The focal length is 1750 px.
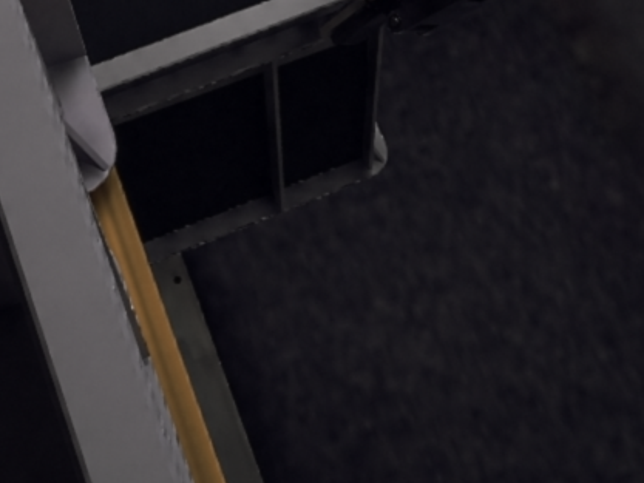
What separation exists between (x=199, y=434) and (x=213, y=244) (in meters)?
1.151

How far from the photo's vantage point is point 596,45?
1.850 m

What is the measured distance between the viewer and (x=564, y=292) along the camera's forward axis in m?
1.768

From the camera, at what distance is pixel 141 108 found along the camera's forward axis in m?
0.934

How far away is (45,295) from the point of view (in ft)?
1.021

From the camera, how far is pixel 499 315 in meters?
1.761

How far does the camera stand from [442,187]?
5.912ft

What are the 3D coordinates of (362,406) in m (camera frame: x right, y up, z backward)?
(0.040, -0.162, -1.733)

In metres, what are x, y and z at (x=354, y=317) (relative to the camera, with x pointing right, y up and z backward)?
(0.033, -0.076, -1.761)

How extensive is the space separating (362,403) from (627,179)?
14.29 inches

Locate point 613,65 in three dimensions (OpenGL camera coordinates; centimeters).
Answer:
(31.1, 18.7, -184.3)

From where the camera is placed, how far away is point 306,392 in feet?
5.701

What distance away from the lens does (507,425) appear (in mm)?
1727

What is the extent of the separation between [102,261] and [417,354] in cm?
144.6

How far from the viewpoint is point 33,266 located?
1.026ft

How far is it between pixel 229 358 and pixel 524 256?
31.6 cm
